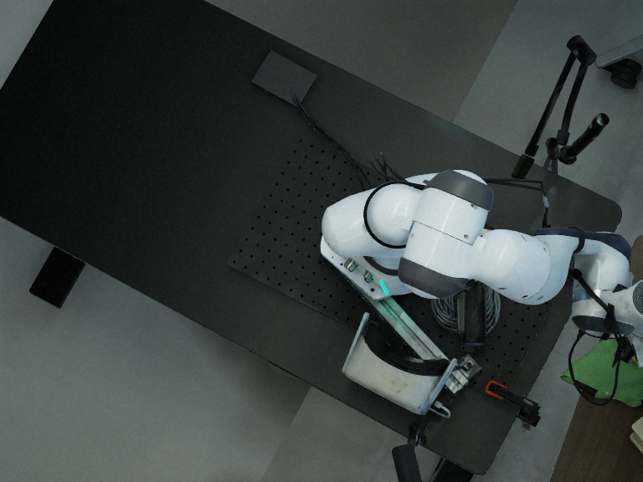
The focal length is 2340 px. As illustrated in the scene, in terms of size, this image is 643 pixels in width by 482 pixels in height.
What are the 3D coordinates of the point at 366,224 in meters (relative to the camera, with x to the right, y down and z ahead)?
(0.076, -0.028, 3.940)

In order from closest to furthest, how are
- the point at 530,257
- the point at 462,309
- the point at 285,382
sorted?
the point at 530,257 < the point at 462,309 < the point at 285,382

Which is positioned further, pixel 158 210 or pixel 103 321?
pixel 103 321

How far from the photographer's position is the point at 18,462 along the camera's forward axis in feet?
17.270

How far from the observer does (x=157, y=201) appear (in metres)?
4.619

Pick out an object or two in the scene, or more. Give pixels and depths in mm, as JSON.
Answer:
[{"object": "headset", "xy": [360, 366], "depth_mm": 4364}]

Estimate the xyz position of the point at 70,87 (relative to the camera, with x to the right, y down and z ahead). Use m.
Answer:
(-0.503, -0.308, 4.687)

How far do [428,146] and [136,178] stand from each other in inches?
22.93

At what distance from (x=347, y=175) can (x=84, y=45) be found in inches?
23.63

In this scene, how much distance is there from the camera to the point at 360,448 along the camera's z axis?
521.0 centimetres

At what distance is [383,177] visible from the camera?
4.590m

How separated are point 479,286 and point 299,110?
0.519 m

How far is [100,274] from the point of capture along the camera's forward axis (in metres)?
5.361

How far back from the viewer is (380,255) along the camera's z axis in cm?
421.2

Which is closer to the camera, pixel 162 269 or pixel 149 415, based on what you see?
pixel 162 269

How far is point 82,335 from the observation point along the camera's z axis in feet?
17.480

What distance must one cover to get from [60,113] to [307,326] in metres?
0.665

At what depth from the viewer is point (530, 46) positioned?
5420 mm
